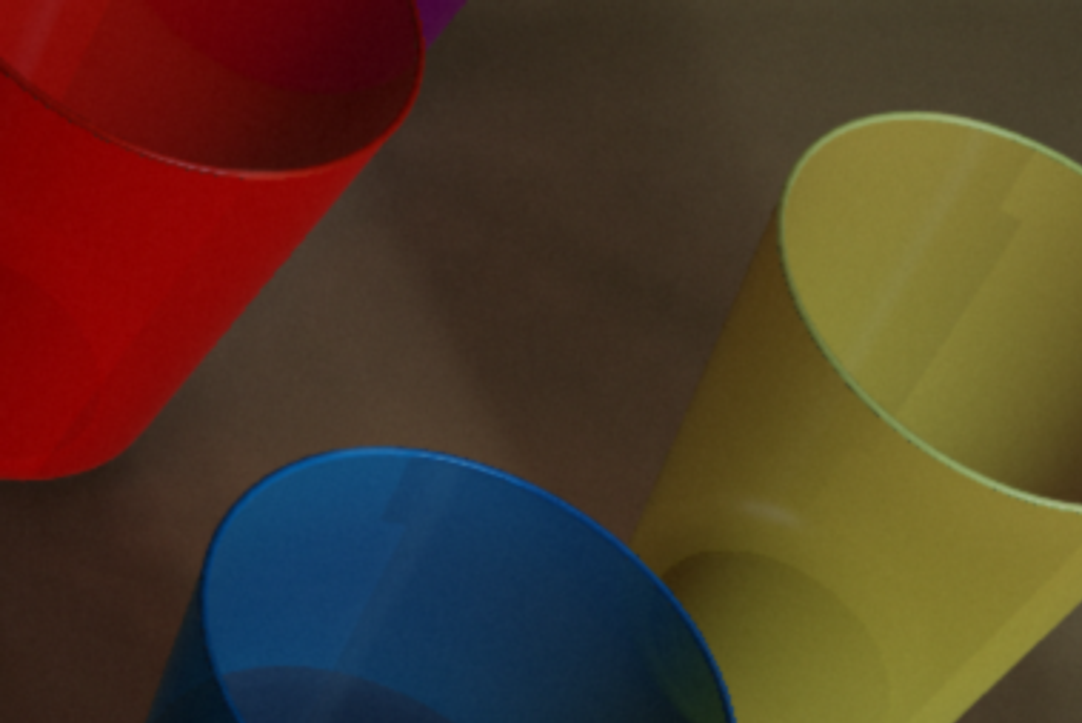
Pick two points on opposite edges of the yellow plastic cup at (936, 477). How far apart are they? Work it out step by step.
True size ≈ 6.9 cm
Opposite edges: (745, 274), (1065, 614)
Apparent size = √((1065 − 745)² + (614 − 274)²) = 467 px
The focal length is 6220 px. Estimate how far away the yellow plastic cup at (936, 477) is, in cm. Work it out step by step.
Distance = focal length × true size ÷ apparent size = 6220 × 6.9 ÷ 467 = 91.9 cm
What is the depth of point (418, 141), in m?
1.010
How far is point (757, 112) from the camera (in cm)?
105.4
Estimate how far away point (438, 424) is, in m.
0.972
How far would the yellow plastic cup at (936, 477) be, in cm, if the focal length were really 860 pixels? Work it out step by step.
Distance = focal length × true size ÷ apparent size = 860 × 6.9 ÷ 467 = 12.7 cm
